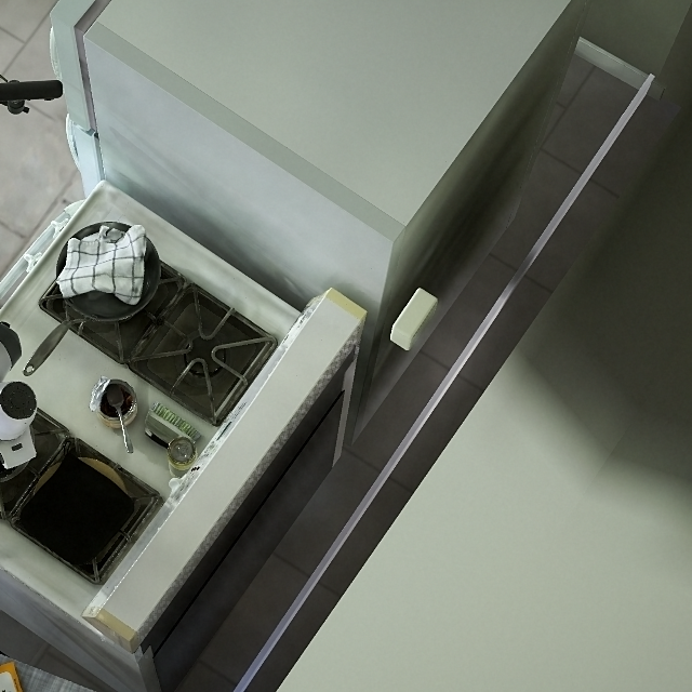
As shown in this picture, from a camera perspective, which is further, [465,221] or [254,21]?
[465,221]

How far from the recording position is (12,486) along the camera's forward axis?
442.4cm

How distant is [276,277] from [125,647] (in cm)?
82.9

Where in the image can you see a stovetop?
(120,350)

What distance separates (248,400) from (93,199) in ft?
2.013

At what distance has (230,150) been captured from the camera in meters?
4.033

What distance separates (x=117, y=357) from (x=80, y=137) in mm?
453

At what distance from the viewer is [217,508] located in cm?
413.0

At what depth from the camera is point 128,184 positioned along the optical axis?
181.91 inches

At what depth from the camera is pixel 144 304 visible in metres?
4.449

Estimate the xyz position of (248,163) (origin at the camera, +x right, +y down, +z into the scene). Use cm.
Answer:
(-17.5, -32.7, 403.5)

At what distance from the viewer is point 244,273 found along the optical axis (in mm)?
4648

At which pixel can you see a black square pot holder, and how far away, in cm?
(79, 518), 433.0 cm

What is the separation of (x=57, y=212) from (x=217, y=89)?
1616mm

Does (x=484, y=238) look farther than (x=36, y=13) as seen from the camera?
No

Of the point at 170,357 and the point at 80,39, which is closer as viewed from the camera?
the point at 80,39

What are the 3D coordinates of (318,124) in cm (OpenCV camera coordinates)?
(-4.9, -39.1, 397.5)

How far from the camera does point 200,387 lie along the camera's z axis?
14.755 feet

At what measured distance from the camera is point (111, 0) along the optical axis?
13.193 ft
